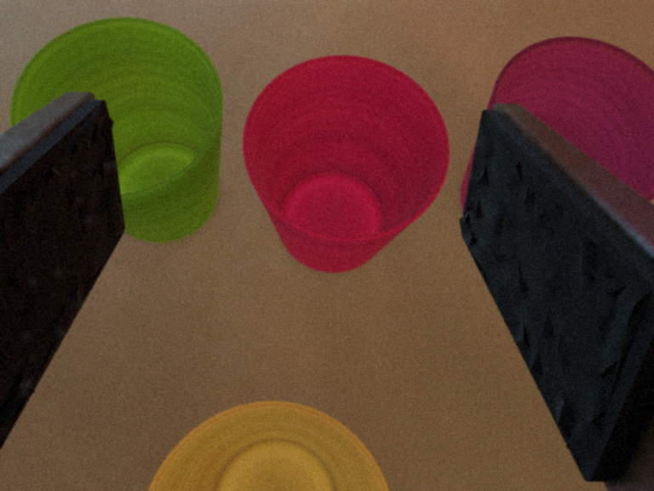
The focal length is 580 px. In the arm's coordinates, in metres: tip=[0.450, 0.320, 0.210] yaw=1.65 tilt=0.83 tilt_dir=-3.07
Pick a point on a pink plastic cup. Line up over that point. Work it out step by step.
Pink plastic cup: pixel (349, 175)
Going straight down, the gripper lands at: (292, 344)
Gap right in the image: about 0.027 m
Gap up in the image: about 0.084 m
Image right, in the arm's axes = (cos(yaw), sin(yaw)) = (cos(1.65), sin(1.65)) = (-0.079, 0.997)
Image up, in the arm's axes = (-sin(yaw), cos(yaw)) = (-0.997, -0.079)
Move = gap right * image right + gap up * image up = 0.027 * (-0.079, 0.997) + 0.084 * (-0.997, -0.079) = (-0.086, 0.020) m
New position = tip + move = (0.450, 0.320) + (-0.086, 0.020) = (0.364, 0.340) m
Distance to move = sqrt((-0.086)^2 + 0.020^2) = 0.088 m
Lined up before the move (within 0.02 m)? 0.088 >= 0.02, so no
